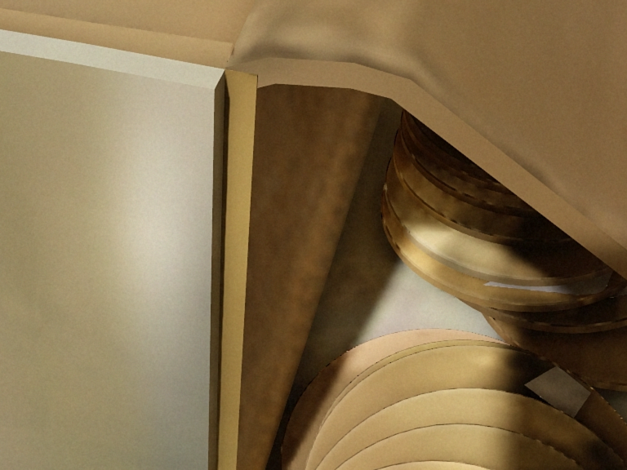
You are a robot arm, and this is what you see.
(1) By how much does the camera's distance to the disc at 436,205 exceed its distance to pixel 0,16 in centimetres?
Solution: 10.8
(2) distance from camera to pixel 272,77 in centimetres?
Solution: 8.4
(3) How much farther away does pixel 19,432 sit than pixel 556,104 in centimetres?
Solution: 4.1
(4) How long would a straight line from the disc at 436,205 to pixel 19,432 be in centimetres?
Solution: 9.3
